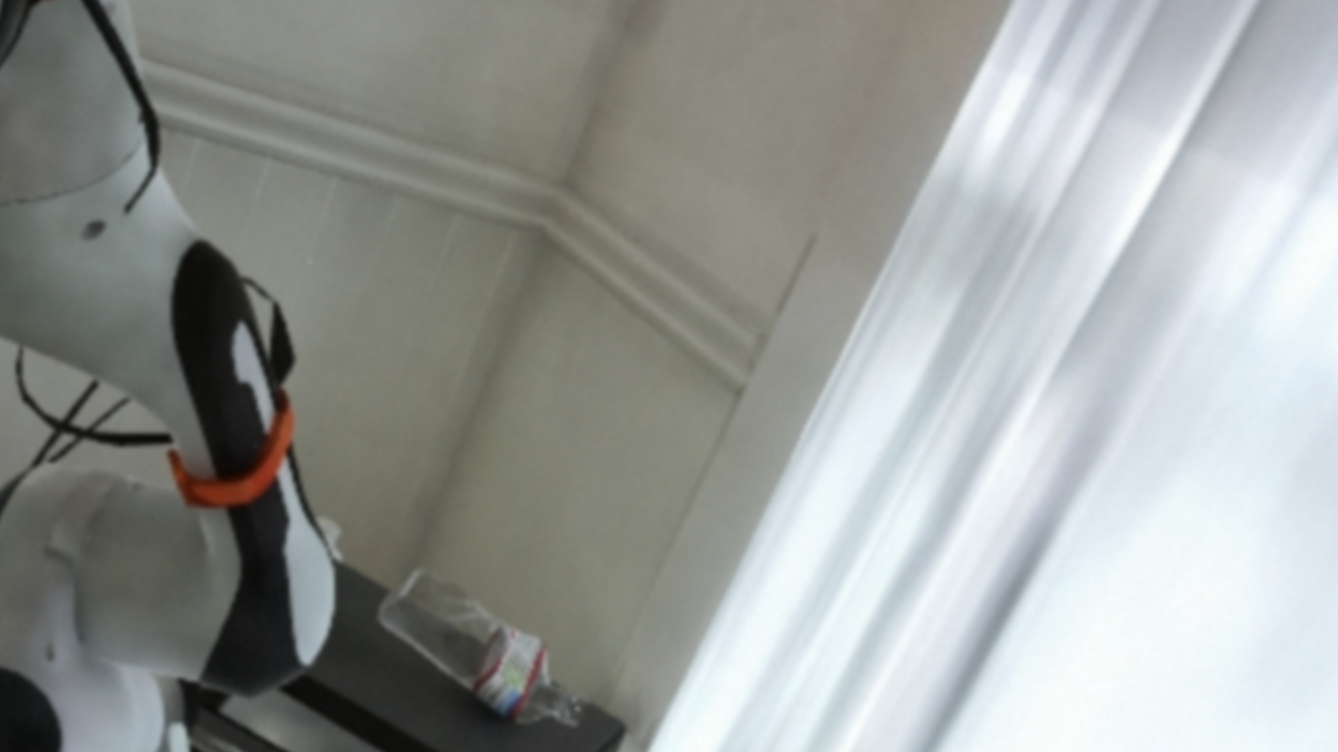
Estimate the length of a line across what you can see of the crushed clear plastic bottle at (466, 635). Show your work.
Actual size ≈ 17.4 cm
Edges: (399, 585), (578, 720)
Size in pixels = sqrt((578 - 399)^2 + (720 - 585)^2) = 224 px
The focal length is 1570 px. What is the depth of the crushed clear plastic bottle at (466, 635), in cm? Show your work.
Depth = focal length * actual size / size in pixels = 1570 * 17.4 / 224 = 122.0 cm
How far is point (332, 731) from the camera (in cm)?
130.3
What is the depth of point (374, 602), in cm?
129.6
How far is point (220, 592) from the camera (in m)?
0.757
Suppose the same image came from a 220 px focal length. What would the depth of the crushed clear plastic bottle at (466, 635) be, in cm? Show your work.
Depth = focal length * actual size / size in pixels = 220 * 17.4 / 224 = 17.1 cm
